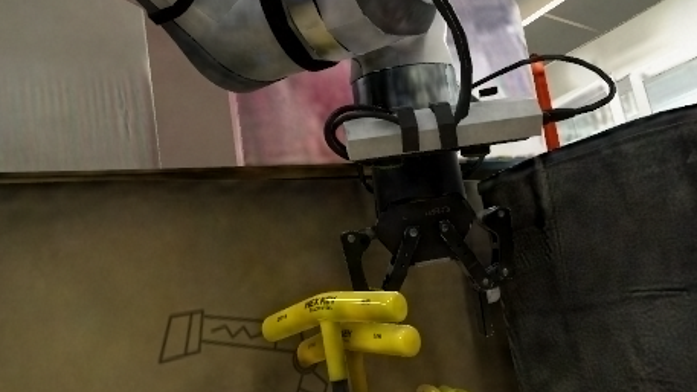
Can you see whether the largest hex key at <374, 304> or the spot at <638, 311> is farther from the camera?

The spot at <638, 311>, by depth.

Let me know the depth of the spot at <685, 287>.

I'd estimate 15.8 inches.

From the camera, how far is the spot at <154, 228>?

16.7 inches, roughly.

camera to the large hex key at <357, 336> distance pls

It's roughly 14.7 inches from the lens.

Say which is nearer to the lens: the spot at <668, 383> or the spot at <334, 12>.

The spot at <334, 12> is in front.

